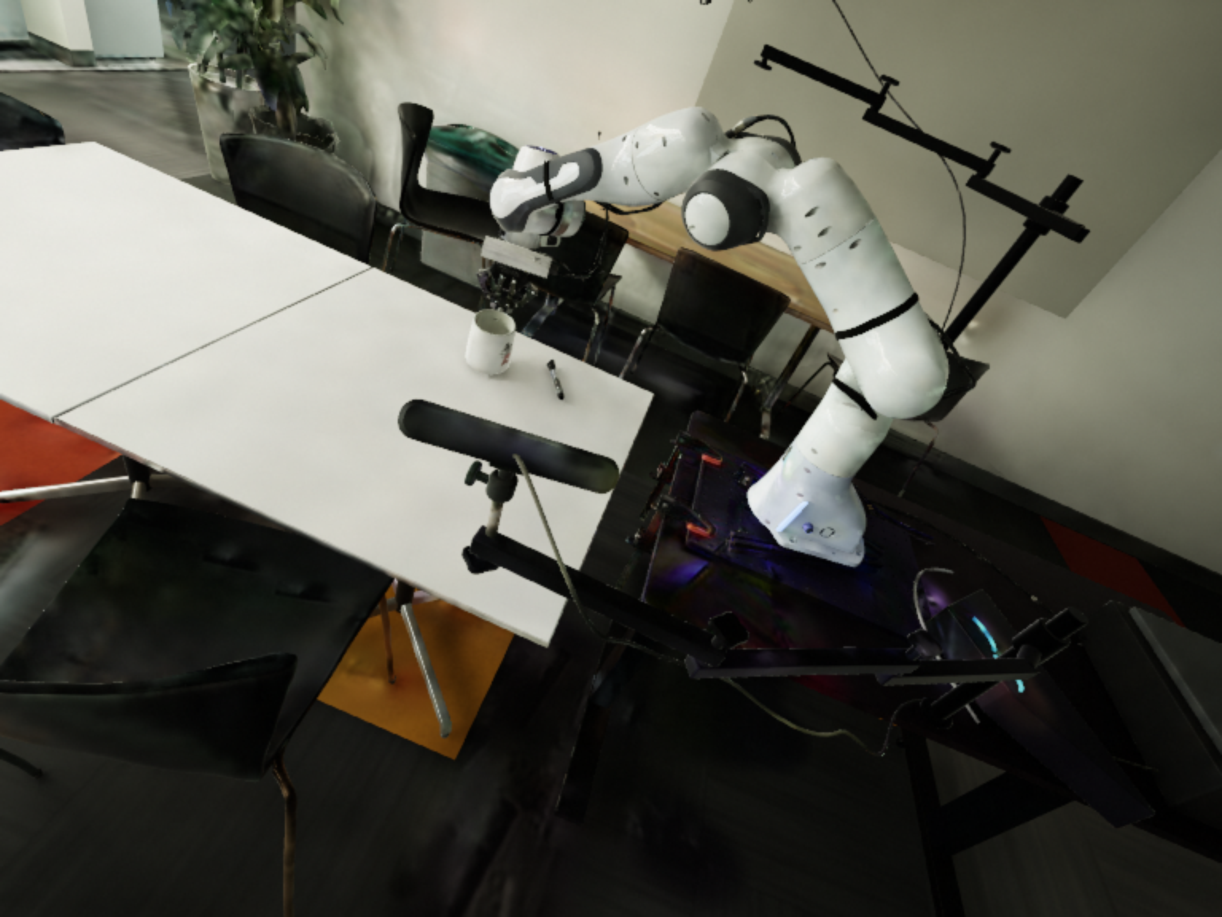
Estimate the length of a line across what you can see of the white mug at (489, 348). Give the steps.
True span ≈ 13.6 cm
Opposite edges: (484, 373), (497, 310)
Span in pixels = √((497 − 484)² + (373 − 310)²) = 64 px
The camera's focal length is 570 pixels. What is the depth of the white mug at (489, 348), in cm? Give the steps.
Distance from the camera = focal length × true span ÷ span in pixels = 570 × 13.6 ÷ 64 = 121.1 cm
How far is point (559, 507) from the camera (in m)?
0.990
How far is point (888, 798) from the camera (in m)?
1.606
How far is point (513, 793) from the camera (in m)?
1.299
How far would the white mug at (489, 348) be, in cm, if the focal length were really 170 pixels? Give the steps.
Distance from the camera = focal length × true span ÷ span in pixels = 170 × 13.6 ÷ 64 = 36.1 cm
